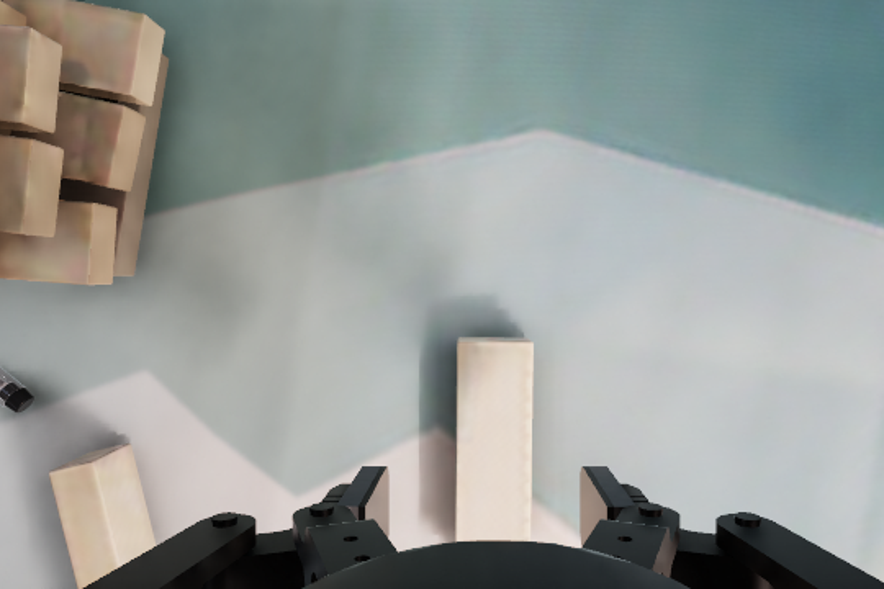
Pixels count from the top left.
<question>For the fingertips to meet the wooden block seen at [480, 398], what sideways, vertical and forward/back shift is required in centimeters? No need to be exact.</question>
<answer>Left 0 cm / up 2 cm / forward 4 cm.</answer>
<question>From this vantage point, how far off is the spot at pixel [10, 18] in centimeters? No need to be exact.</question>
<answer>20 cm.</answer>
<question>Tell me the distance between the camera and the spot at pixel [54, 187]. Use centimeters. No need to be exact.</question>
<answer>19 cm.</answer>
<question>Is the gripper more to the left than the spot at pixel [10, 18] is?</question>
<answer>Nope.</answer>
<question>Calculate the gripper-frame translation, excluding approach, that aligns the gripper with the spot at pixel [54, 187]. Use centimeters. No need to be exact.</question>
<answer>Left 12 cm / up 9 cm.</answer>
